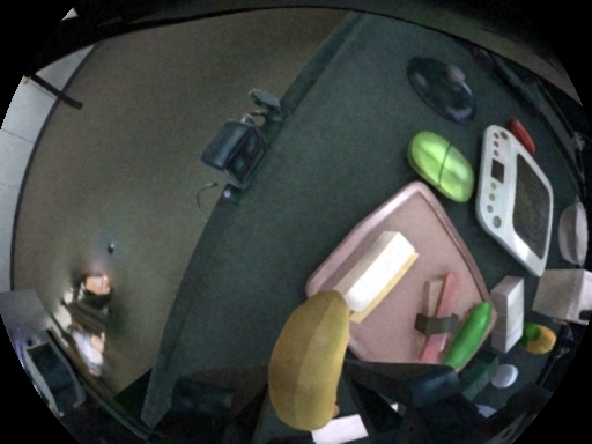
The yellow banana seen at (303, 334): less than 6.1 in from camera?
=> Yes.
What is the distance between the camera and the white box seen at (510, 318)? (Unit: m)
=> Approx. 0.143 m.
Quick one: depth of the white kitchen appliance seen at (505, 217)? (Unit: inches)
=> Approx. 5.9 in.
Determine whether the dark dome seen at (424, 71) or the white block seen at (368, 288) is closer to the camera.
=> The white block.
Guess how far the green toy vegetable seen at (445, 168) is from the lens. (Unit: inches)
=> Approx. 6.7 in.
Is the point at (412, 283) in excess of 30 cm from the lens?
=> No.
